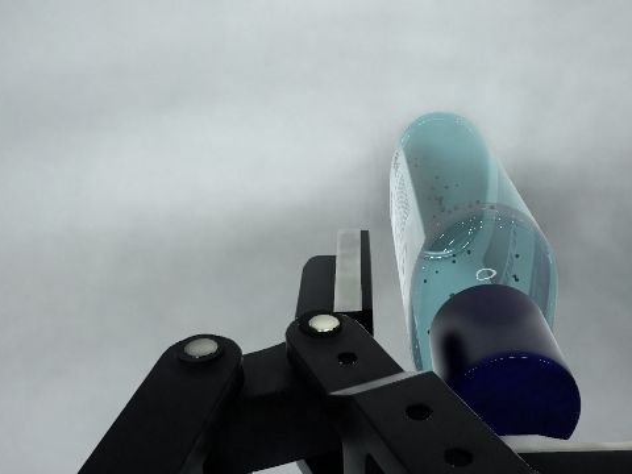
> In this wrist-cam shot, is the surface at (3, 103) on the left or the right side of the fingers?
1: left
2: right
1
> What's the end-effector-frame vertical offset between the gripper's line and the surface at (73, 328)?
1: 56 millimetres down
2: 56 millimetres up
1
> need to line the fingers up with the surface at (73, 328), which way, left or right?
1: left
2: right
1
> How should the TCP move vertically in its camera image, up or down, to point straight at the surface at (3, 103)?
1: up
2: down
1
